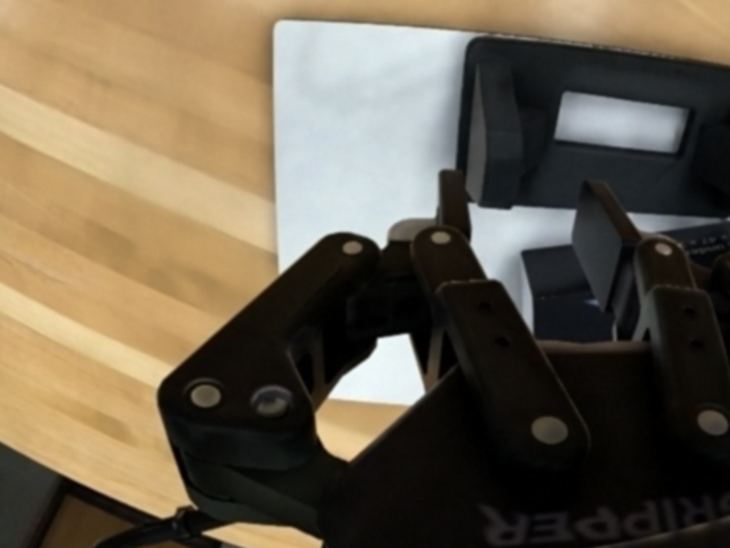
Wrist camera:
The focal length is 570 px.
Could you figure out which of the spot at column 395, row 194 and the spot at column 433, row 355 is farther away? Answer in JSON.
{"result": "spot at column 395, row 194"}
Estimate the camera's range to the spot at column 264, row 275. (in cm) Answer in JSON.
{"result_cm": 28.2}
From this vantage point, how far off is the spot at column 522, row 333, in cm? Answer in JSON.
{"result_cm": 8.8}
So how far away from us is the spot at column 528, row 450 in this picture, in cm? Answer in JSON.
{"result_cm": 6.9}
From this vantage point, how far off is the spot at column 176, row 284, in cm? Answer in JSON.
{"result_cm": 29.2}
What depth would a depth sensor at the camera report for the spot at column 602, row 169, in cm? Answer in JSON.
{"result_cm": 21.8}
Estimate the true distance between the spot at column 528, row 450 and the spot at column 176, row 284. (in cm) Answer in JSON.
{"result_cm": 25.3}
